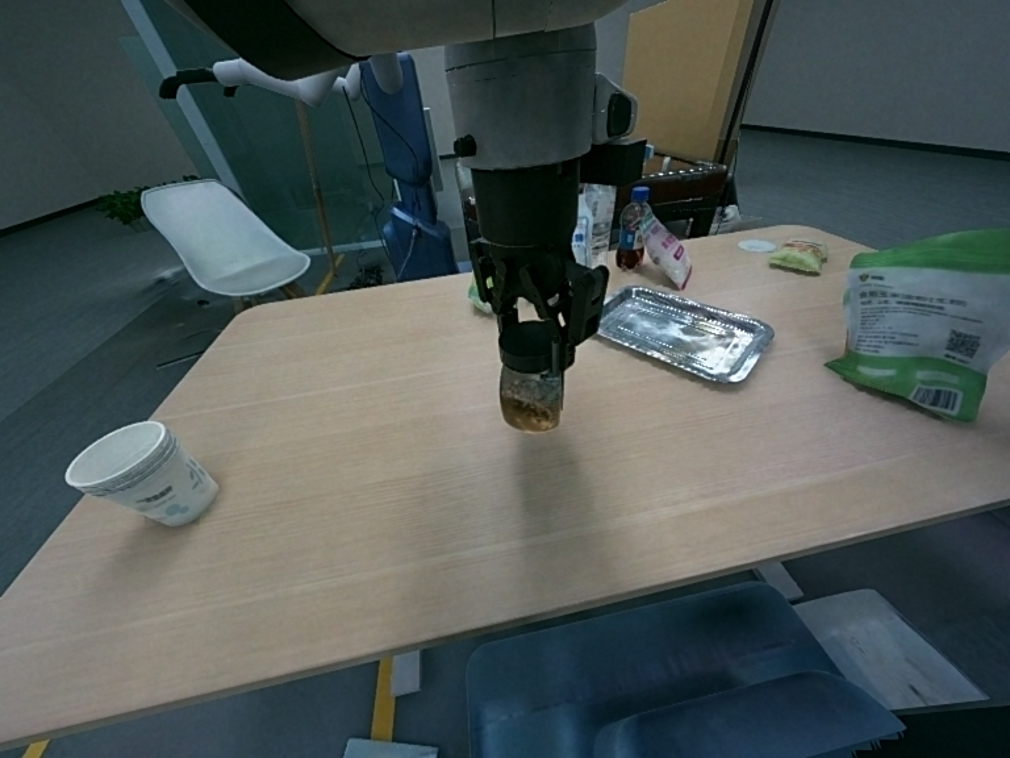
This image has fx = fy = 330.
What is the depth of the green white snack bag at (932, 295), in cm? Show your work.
Physical size: about 18.1 cm
Opposite edges: (906, 397), (948, 234)
Apparent size = sqrt((948 - 906)^2 + (397 - 234)^2) = 168 px
Depth = focal length * physical size / apparent size = 330 * 18.1 / 168 = 35.6 cm
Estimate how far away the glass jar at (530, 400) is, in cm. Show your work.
Physical size: about 6.1 cm
Opposite edges: (499, 397), (562, 403)
Apparent size = sqrt((562 - 499)^2 + (403 - 397)^2) = 63 px
Depth = focal length * physical size / apparent size = 330 * 6.1 / 63 = 32.0 cm
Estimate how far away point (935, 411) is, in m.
0.384
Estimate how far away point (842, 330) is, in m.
0.520
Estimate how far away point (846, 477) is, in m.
0.343
